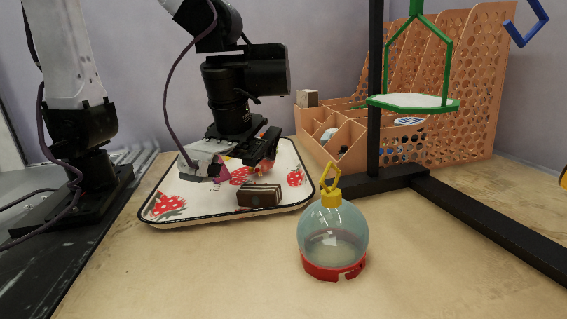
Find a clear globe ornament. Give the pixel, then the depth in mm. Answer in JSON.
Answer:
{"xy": [327, 249], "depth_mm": 283}

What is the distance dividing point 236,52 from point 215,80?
1.308 feet

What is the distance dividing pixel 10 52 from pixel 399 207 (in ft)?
2.910

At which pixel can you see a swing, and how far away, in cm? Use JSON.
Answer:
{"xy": [425, 101], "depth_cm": 32.4}

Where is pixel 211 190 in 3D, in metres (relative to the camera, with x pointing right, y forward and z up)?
(-0.126, 0.525, -0.054)

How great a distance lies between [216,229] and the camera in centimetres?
41.1

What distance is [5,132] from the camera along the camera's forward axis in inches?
27.28

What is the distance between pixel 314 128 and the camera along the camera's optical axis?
704 millimetres

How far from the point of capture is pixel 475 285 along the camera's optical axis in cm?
27.4

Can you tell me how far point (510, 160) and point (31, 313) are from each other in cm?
73.2

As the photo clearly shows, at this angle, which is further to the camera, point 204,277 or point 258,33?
point 258,33

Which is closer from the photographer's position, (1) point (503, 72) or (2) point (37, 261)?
(2) point (37, 261)

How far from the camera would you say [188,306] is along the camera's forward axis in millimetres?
292

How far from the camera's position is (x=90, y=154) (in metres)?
0.483

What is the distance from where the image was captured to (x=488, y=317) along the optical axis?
0.796 feet

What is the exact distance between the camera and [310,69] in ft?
2.593

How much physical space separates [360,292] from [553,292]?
0.177m

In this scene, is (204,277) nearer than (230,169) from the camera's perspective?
Yes

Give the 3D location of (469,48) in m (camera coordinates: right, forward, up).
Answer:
(0.307, 0.458, 0.183)
